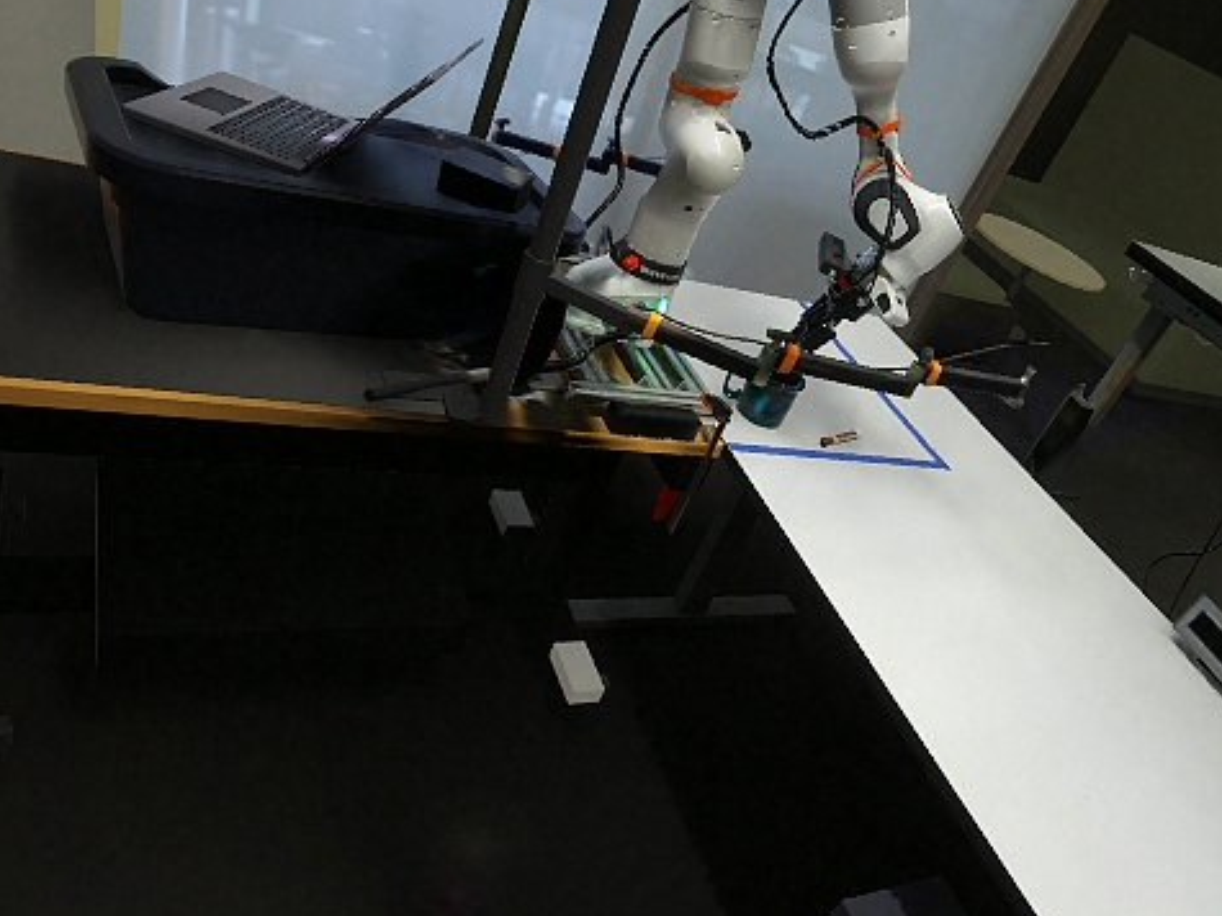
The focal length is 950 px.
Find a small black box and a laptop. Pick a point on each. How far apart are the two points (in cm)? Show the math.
Small black box: at (466, 183), depth: about 138.7 cm
Laptop: at (207, 117), depth: about 127.1 cm
Offset across the image: about 32.3 cm
Depth offset = 138.7 - 127.1 = 11.6 cm
Distance = sqrt(offset across the image^2 + depth offset^2) = sqrt(32.3^2 + 11.6^2) = 34.3 cm
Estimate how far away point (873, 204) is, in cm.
145.5
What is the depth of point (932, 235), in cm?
147.6
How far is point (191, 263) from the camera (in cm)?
120.6
